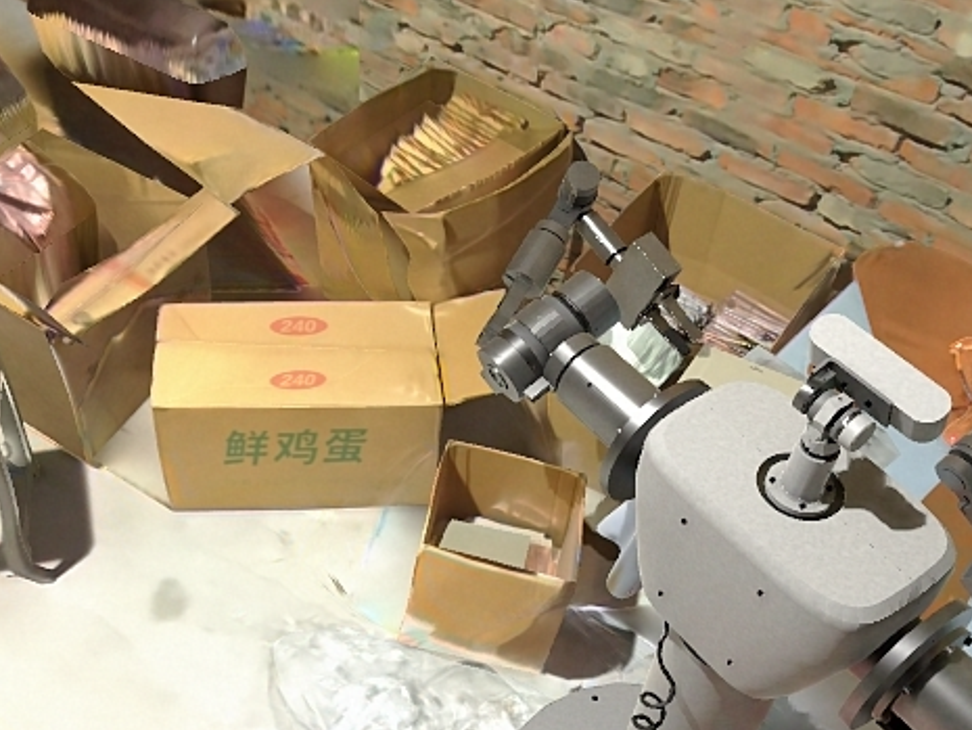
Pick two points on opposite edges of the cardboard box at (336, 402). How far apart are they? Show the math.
Physical span ≈ 68.0 cm
Endpoints: (152, 410), (486, 396)
Span in the image = √((486 − 152)² + (410 − 396)²) = 334 px
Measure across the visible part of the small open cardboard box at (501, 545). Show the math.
Physical span ≈ 42.3 cm
Endpoints: (475, 660), (523, 456)
Span in the image = √((523 − 475)² + (660 − 456)²) = 210 px
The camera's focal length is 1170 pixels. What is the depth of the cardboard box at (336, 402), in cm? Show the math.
Depth = focal length × physical span ÷ span in the image = 1170 × 68.0 ÷ 334 = 238.2 cm
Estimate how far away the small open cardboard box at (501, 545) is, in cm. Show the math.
Depth = focal length × physical span ÷ span in the image = 1170 × 42.3 ÷ 210 = 235.7 cm
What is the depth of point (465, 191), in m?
2.565
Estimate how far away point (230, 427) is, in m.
2.413
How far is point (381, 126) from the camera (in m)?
2.823
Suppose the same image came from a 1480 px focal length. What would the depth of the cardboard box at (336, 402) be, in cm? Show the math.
Depth = focal length × physical span ÷ span in the image = 1480 × 68.0 ÷ 334 = 301.3 cm
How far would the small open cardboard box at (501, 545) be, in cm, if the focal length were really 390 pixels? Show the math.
Depth = focal length × physical span ÷ span in the image = 390 × 42.3 ÷ 210 = 78.6 cm
